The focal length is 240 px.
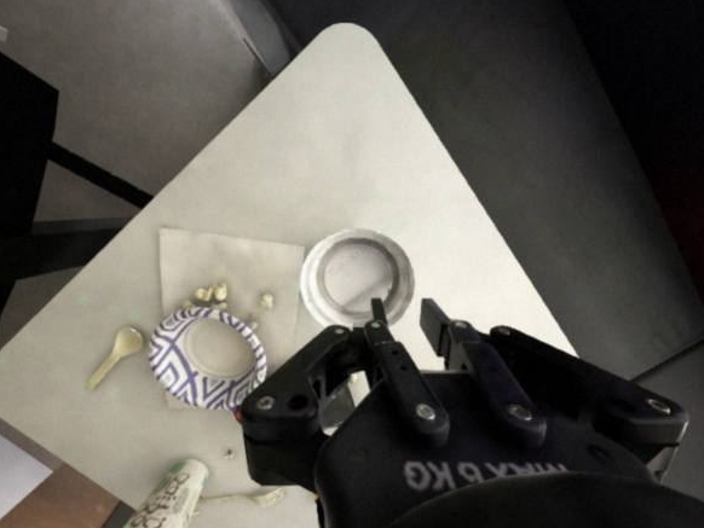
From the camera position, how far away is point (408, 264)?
0.189 m

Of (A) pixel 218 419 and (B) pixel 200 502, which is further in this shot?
(B) pixel 200 502

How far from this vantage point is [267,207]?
0.295 m

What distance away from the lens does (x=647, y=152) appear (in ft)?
1.646

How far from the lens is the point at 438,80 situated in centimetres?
48.6

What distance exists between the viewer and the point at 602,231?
1.832 ft

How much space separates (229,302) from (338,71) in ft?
1.020

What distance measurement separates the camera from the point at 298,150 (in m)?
0.279

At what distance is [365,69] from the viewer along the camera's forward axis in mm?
259

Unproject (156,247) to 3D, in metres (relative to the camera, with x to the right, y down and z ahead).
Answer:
(-0.251, -0.022, 0.308)

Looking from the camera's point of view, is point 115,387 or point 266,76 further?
point 266,76

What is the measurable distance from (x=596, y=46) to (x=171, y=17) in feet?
4.188

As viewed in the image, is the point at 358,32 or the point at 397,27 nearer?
the point at 358,32

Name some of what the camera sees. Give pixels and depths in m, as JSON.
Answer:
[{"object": "cream spoon", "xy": [132, 341], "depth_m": 0.339}, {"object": "white blue patterned bowl", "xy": [194, 348], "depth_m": 0.341}, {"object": "paper cup", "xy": [157, 520], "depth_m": 0.313}]

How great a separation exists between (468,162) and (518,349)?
528 millimetres

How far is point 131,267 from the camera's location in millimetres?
315

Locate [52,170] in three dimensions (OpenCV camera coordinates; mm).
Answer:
(-1222, -381, 983)

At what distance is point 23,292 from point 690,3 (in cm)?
223.0
